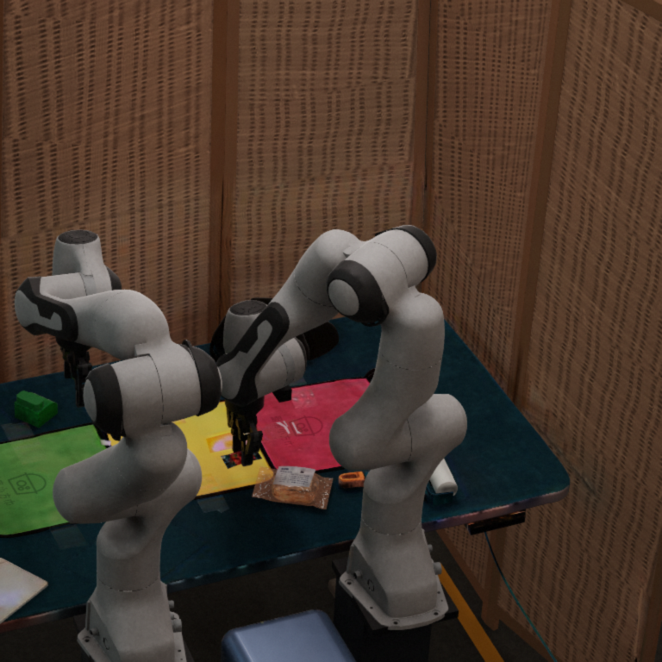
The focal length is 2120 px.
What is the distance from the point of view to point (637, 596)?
14.662 ft

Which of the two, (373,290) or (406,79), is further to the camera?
(406,79)

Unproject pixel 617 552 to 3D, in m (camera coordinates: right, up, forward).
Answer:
(0.604, -0.466, 4.477)

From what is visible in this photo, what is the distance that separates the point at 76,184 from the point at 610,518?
133.7cm

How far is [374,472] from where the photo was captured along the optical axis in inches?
151.16

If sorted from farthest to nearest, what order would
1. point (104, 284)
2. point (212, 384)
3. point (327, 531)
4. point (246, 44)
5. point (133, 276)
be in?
point (133, 276)
point (246, 44)
point (327, 531)
point (104, 284)
point (212, 384)

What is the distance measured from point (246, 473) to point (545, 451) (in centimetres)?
61.3

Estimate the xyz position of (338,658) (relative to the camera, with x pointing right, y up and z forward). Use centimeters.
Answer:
(1.3, -57.7, 374.0)

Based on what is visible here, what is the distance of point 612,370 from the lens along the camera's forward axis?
4301 millimetres

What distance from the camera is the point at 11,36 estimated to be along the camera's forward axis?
14.348ft

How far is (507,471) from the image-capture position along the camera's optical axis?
425.6 cm

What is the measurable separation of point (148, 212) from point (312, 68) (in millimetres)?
470

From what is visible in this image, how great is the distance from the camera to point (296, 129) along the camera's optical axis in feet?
14.927

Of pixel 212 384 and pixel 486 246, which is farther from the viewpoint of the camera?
pixel 486 246

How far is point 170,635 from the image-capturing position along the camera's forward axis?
3.703 metres

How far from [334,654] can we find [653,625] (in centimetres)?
97.0

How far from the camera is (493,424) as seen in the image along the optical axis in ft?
14.386
